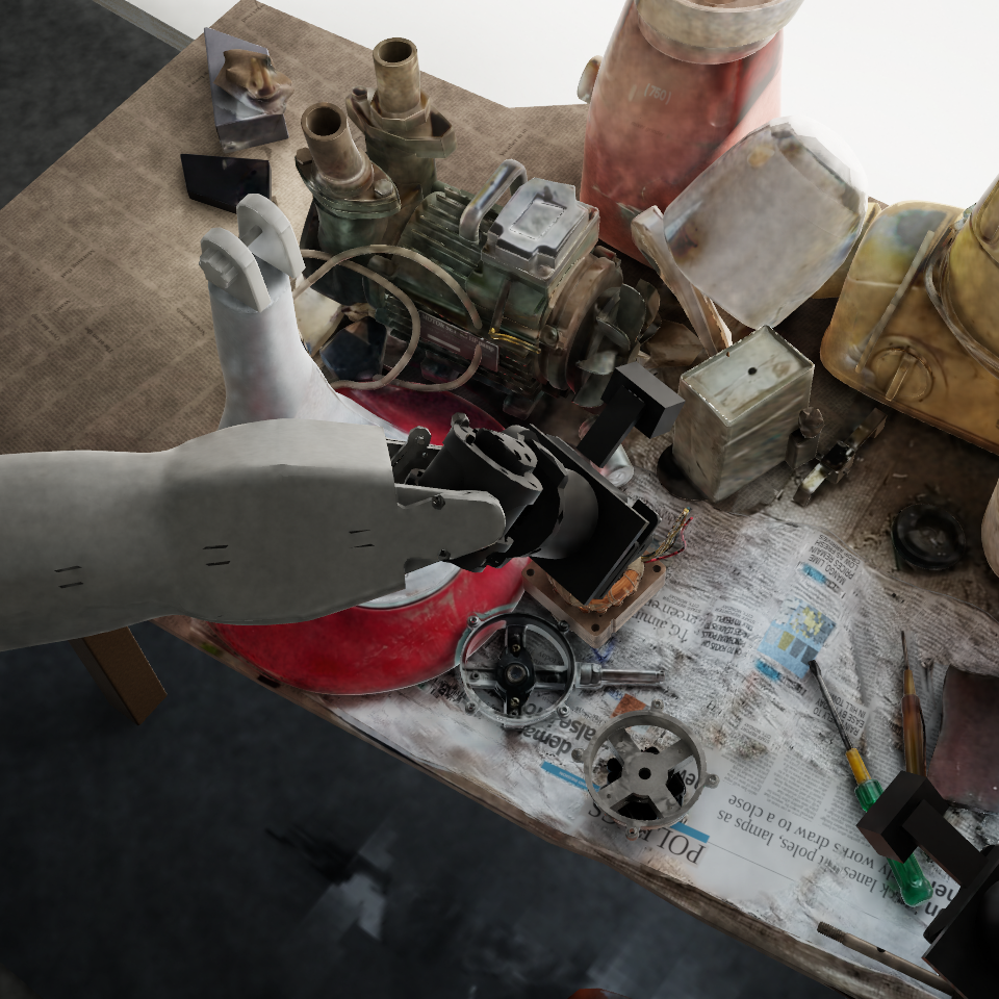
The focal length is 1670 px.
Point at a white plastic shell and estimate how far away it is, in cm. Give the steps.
Pixel: (779, 202)
Endpoints: (674, 294), (857, 159)
Span in the image = sqrt((857 - 674)**2 + (294 - 159)**2) = 227 px
Actual span ~ 16.1 cm
Distance from the camera = focal length * actual span / span in the image = 1670 * 16.1 / 227 = 118.4 cm
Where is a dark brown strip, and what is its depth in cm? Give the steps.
Pixel: (970, 695)
Endpoints: (961, 808), (985, 674)
Span in the image = sqrt((985 - 961)**2 + (808 - 674)**2) = 136 px
Actual span ~ 9.7 cm
Distance from the camera = focal length * actual span / span in the image = 1670 * 9.7 / 136 = 119.1 cm
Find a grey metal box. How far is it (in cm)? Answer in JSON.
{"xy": [717, 445], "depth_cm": 118.6}
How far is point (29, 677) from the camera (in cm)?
199.8
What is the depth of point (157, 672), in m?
2.00
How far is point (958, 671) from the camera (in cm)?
116.1
